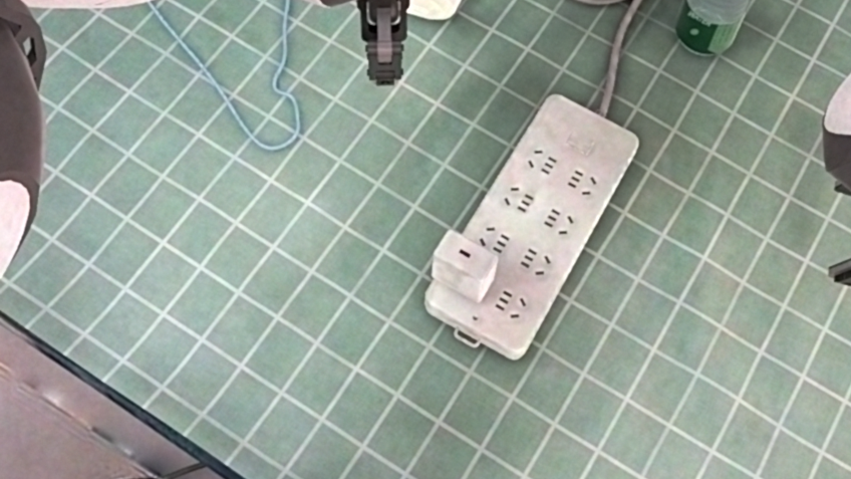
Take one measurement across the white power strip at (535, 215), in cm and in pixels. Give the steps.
True size ≈ 23.1 cm
Opposite edges: (464, 342), (596, 110)
Apparent size = √((596 − 464)² + (342 − 110)²) = 267 px
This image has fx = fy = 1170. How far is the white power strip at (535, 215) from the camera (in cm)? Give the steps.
Distance = focal length × true size ÷ apparent size = 1170 × 23.1 ÷ 267 = 101.2 cm
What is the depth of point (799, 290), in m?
0.988
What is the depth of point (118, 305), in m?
0.928
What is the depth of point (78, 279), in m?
0.935
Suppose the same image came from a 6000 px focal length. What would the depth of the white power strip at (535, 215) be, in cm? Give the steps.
Distance = focal length × true size ÷ apparent size = 6000 × 23.1 ÷ 267 = 519.1 cm
